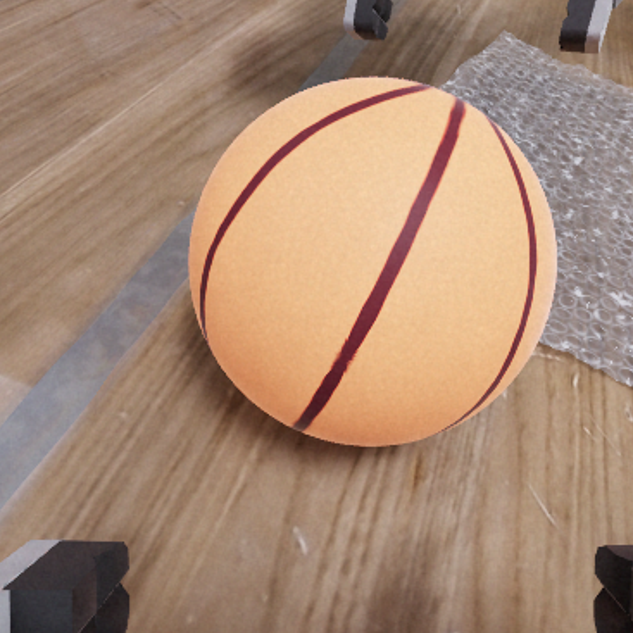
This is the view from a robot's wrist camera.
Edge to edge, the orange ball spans 9.8 cm.
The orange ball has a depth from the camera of 11.6 cm.
